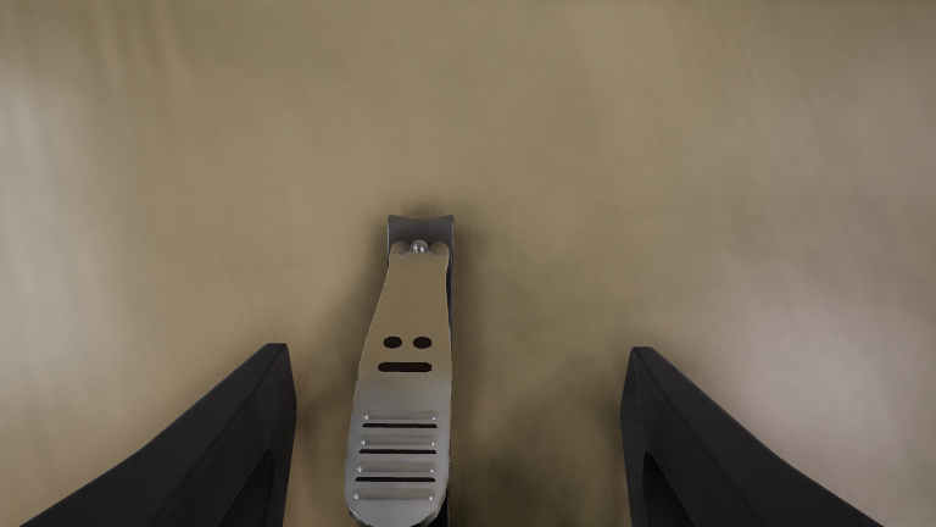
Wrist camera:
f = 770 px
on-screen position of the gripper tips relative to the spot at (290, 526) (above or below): Above
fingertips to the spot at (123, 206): 6cm
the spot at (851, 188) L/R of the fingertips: Right
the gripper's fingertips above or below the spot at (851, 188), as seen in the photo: Below
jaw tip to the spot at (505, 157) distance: 4cm
